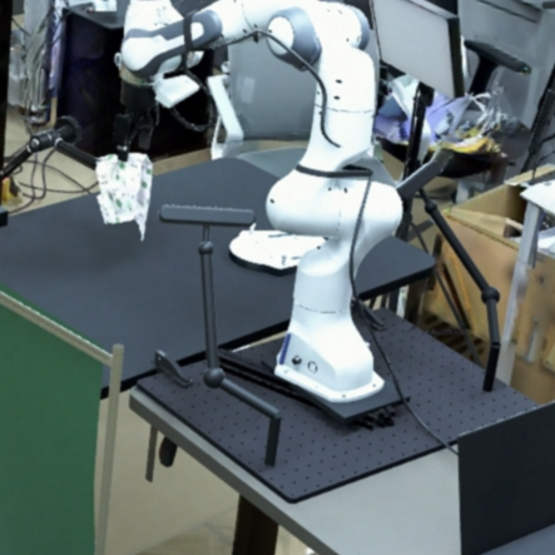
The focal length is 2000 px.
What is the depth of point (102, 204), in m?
4.179
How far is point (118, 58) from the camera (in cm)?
410.0
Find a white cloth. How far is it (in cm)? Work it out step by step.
Pixel: (125, 187)
Opposite edges: (97, 196), (149, 196)
Size in pixels = 149 - 97 = 52 px
Physical size ~ 10.7 cm
Depth = focal length * physical size / size in pixels = 2000 * 10.7 / 52 = 411.5 cm
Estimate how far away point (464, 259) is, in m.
4.014
